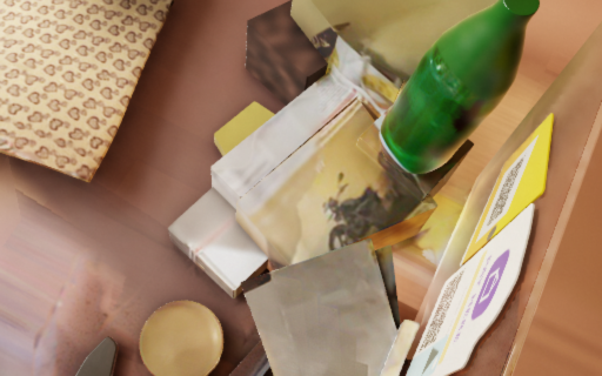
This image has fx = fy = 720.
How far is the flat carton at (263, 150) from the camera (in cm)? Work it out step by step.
Real span ~ 17.1 cm
Opposite edges: (218, 191), (339, 83)
Apparent span = sqrt((339 - 218)**2 + (191 - 83)**2) = 162 px
Distance = focal length * real span / apparent span = 720 * 17.1 / 162 = 76.0 cm
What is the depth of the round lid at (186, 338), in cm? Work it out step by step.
Real span ~ 8.0 cm
Opposite edges: (140, 338), (223, 338)
Apparent span = 223 - 140 = 83 px
Distance = focal length * real span / apparent span = 720 * 8.0 / 83 = 69.4 cm
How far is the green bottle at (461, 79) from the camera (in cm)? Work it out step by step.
Real span ~ 7.2 cm
Opposite edges: (428, 49), (494, 108)
Apparent span = sqrt((494 - 428)**2 + (108 - 49)**2) = 89 px
Distance = focal length * real span / apparent span = 720 * 7.2 / 89 = 58.2 cm
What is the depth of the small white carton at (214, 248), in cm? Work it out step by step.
Real span ~ 5.9 cm
Opposite edges: (198, 265), (239, 225)
Apparent span = sqrt((239 - 198)**2 + (265 - 225)**2) = 57 px
Distance = focal length * real span / apparent span = 720 * 5.9 / 57 = 74.5 cm
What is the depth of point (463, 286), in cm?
54.0
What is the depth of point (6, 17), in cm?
79.4
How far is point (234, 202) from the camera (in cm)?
73.6
